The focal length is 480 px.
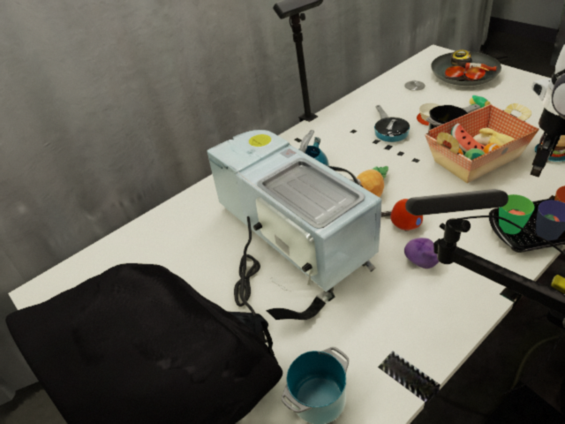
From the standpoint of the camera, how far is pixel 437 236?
1229 millimetres

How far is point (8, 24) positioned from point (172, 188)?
2.729ft

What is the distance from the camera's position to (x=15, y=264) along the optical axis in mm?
1567

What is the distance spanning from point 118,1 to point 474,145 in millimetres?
1174

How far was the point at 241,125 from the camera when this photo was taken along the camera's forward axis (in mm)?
2082

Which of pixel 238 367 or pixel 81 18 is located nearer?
pixel 238 367

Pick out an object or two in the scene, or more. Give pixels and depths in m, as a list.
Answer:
- black backpack (149, 338): 0.879 m
- tape measure (463, 55): 1.834 m
- red gingham basket (447, 143): 1.448 m
- red safety glasses (459, 76): 1.771 m
- teal pot (316, 388): 0.957 m
- light blue toaster oven (259, 147): 1.242 m

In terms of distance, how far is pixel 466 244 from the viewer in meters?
1.199

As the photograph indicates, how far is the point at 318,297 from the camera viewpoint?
1.119 meters

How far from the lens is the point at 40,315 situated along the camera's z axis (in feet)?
3.277

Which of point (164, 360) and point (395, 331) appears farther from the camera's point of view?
point (395, 331)

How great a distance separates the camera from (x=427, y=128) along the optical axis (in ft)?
5.209

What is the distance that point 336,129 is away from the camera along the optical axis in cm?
163.9

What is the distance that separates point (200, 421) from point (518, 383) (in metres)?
1.310

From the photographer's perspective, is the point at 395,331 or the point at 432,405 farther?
the point at 432,405

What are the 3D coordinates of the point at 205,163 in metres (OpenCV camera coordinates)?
(-0.324, -0.202, 2.000)

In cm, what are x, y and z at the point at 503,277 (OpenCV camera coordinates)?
(37.6, 11.2, 81.1)

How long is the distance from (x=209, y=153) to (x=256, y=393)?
63.3cm
